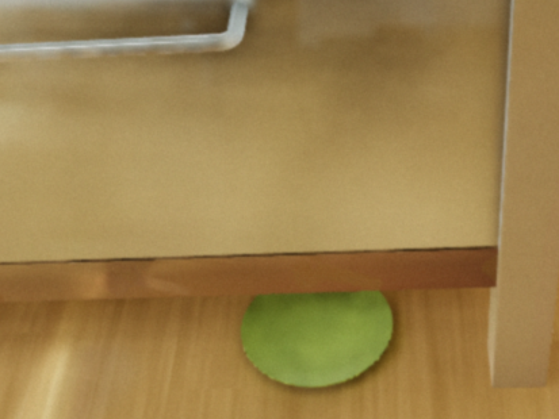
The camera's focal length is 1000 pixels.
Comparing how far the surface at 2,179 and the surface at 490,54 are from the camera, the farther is the surface at 2,179.
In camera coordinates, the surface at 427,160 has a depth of 673 mm.
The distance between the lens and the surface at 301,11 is 601 mm.
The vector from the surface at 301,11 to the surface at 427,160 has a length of 142 mm.
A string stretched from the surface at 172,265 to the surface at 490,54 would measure 291 mm.
